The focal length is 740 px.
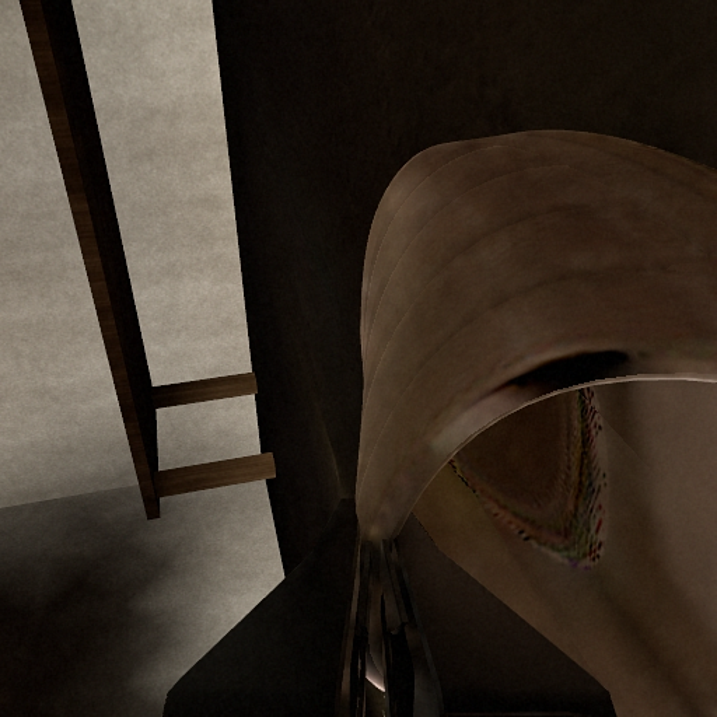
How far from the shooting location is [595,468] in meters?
0.181

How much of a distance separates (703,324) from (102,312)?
193.8 centimetres

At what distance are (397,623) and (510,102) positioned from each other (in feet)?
0.889

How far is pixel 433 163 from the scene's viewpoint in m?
0.188

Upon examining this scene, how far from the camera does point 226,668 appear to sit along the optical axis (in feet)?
0.300

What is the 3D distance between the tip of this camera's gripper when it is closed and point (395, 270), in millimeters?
58

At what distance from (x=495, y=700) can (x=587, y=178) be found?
10.9cm

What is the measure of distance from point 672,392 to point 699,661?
0.056 meters

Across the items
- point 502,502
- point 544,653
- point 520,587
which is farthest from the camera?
point 502,502

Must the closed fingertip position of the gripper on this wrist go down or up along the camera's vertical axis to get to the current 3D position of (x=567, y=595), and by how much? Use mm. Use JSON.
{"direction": "down", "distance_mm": 23}

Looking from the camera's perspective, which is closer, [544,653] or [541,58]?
[544,653]

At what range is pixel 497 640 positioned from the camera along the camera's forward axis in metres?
0.098

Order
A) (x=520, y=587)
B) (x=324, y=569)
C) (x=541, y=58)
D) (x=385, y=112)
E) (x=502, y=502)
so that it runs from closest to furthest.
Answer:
(x=324, y=569)
(x=520, y=587)
(x=502, y=502)
(x=541, y=58)
(x=385, y=112)

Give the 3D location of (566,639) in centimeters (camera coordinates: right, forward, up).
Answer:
(5.0, 17.9, -6.8)

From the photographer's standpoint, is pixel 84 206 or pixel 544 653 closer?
pixel 544 653

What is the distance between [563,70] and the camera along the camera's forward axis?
277 mm

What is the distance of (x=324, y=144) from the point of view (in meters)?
0.757

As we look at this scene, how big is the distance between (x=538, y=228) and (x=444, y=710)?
0.297 feet

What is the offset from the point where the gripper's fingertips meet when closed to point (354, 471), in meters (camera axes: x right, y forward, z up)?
(-0.008, 0.704, -0.095)

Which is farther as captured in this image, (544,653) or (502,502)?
(502,502)

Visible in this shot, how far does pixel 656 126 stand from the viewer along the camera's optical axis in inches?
9.02

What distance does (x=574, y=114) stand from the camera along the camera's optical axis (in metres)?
0.274

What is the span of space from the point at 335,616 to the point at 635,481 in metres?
0.090

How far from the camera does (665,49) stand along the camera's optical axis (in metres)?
0.219

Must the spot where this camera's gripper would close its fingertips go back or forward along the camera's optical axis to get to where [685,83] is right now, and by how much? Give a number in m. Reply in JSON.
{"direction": "forward", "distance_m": 0.050}

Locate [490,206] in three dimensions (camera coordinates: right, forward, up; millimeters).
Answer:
(28, 155, 32)

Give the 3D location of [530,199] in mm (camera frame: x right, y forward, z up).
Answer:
(35, 152, 33)
